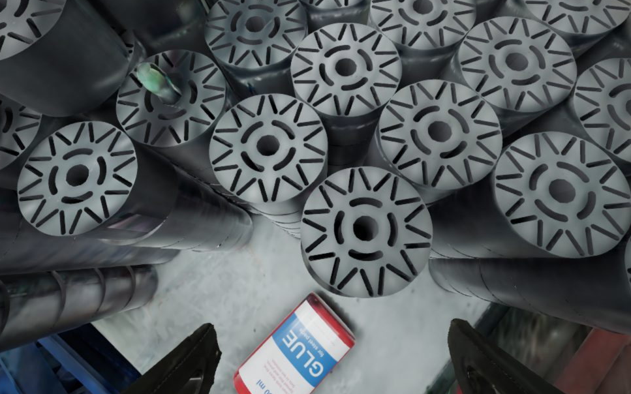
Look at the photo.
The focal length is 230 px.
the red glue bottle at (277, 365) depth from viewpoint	293mm
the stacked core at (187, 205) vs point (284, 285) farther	point (284, 285)
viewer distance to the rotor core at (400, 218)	131mm
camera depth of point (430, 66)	175mm
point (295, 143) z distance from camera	147mm
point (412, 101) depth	150mm
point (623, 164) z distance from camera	136mm
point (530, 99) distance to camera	146mm
